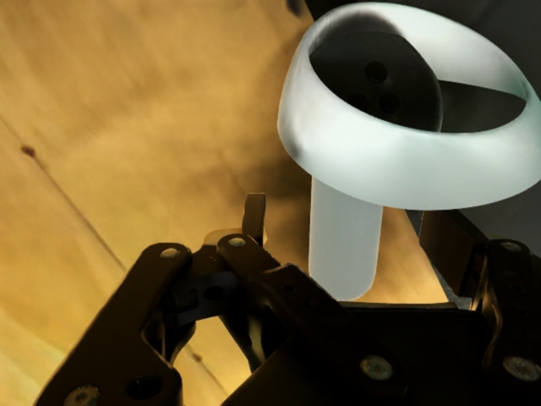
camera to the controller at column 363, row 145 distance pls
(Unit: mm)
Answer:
127 millimeters
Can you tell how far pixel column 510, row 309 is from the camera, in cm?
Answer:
8.6 centimeters
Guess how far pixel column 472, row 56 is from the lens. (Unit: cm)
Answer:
16.0 centimeters
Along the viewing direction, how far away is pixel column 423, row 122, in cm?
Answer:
15.3 centimeters
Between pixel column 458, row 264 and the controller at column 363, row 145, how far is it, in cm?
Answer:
5.1 centimeters
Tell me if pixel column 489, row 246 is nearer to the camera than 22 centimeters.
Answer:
yes
